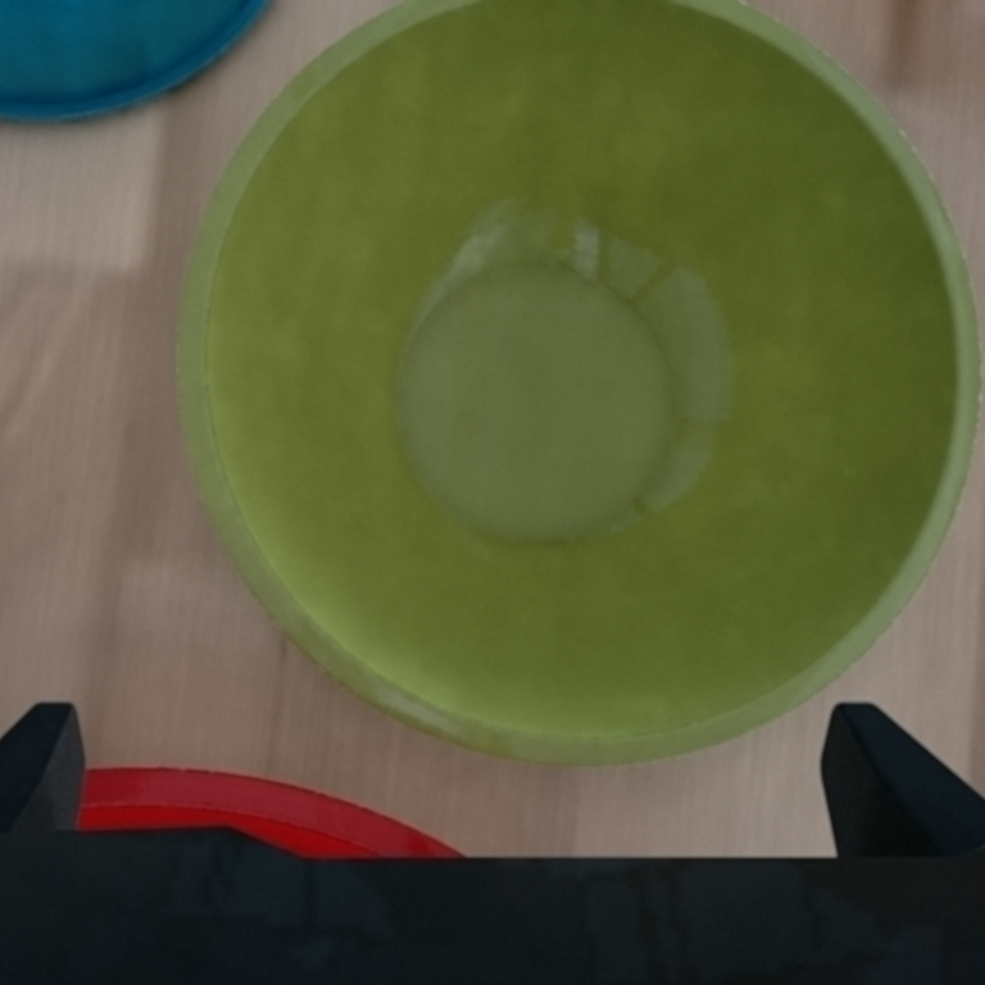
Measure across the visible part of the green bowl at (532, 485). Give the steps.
Real size ≈ 18.5 cm
Edges: (178, 383), (980, 383)
Size in the image = 980 - 178 = 802 px
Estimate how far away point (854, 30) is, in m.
0.403
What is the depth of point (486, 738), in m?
0.300
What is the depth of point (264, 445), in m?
0.338
